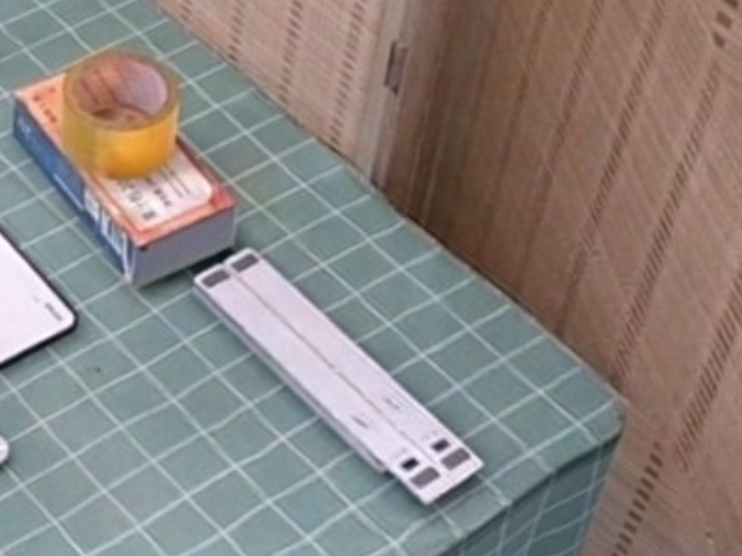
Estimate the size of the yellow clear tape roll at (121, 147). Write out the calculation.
True span ≈ 11.0 cm
Opposite edges: (116, 180), (122, 50)
Span in pixels = sqrt((122 - 116)^2 + (180 - 50)^2) = 130 px
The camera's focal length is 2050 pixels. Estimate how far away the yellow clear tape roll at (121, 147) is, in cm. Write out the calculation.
Depth = focal length * true span / span in pixels = 2050 * 11.0 / 130 = 173.5 cm
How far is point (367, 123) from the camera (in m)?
1.737
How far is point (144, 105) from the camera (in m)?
1.710
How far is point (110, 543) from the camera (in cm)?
150.4
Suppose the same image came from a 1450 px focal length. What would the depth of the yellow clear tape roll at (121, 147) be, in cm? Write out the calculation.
Depth = focal length * true span / span in pixels = 1450 * 11.0 / 130 = 122.7 cm
